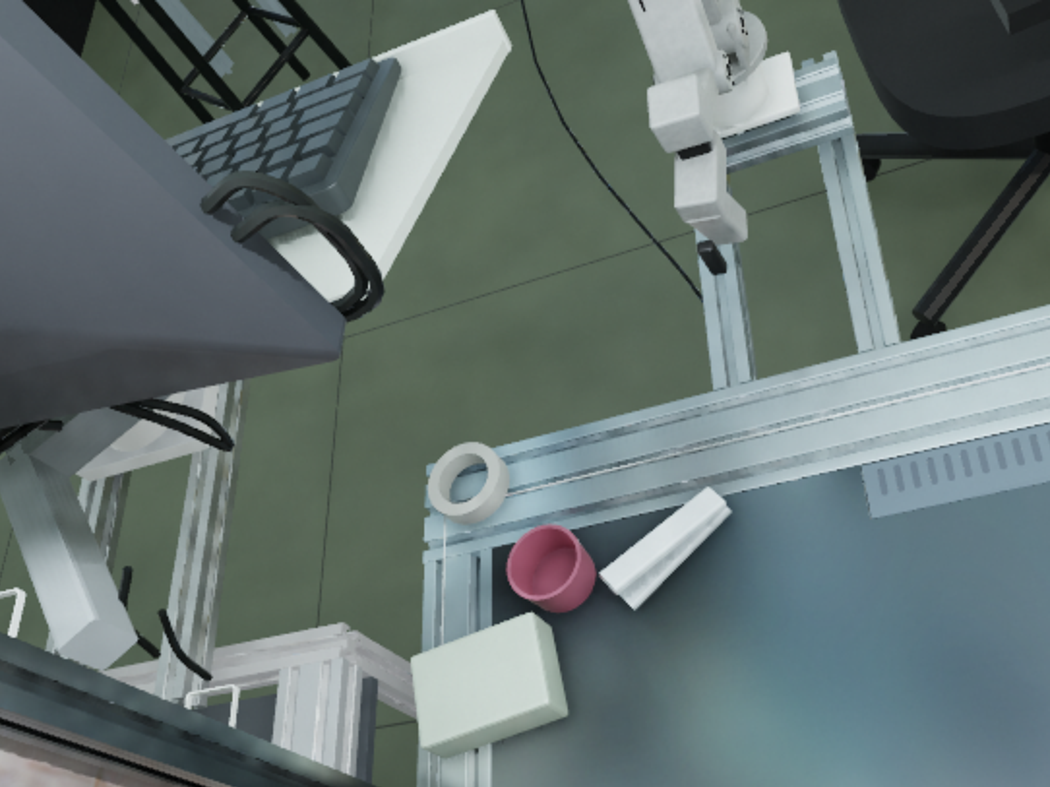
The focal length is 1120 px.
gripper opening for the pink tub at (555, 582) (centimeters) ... 6.4
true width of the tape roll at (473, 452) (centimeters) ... 6.3
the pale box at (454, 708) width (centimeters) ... 10.4
